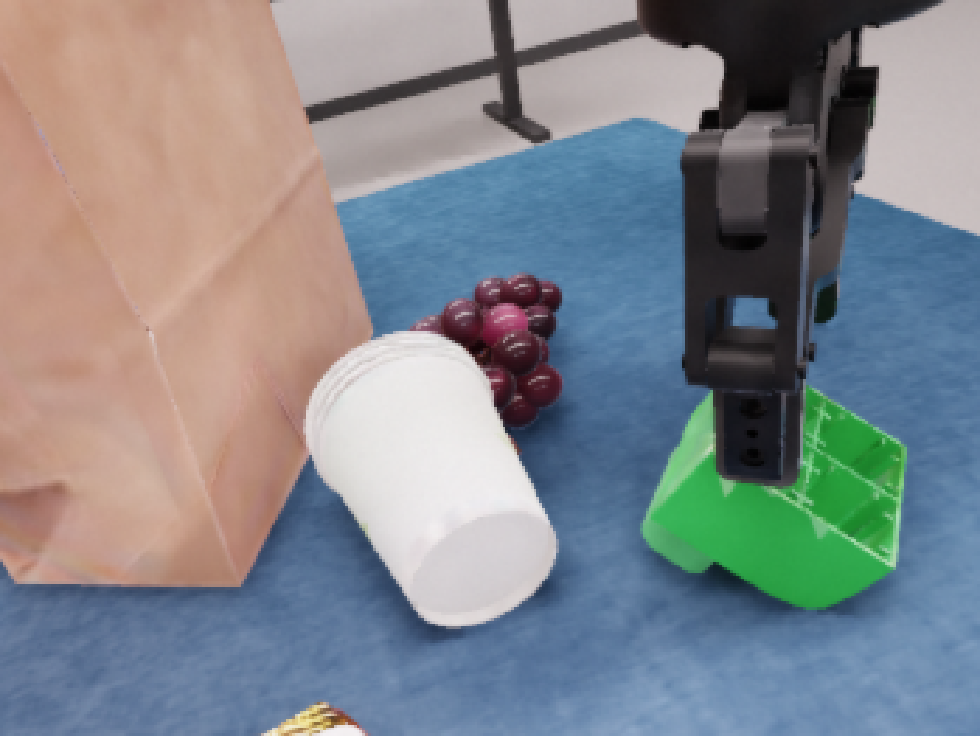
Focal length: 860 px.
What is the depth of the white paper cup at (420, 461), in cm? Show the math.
Actual size ≈ 10.2 cm
Opposite edges: (370, 361), (497, 614)
Size in pixels = √((497 − 370)² + (614 − 361)²) = 283 px
Distance from the camera = focal length × actual size / size in pixels = 860 × 10.2 / 283 = 31.0 cm
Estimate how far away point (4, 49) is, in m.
0.250
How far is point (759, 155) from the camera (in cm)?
17.5
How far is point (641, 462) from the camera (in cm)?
35.9
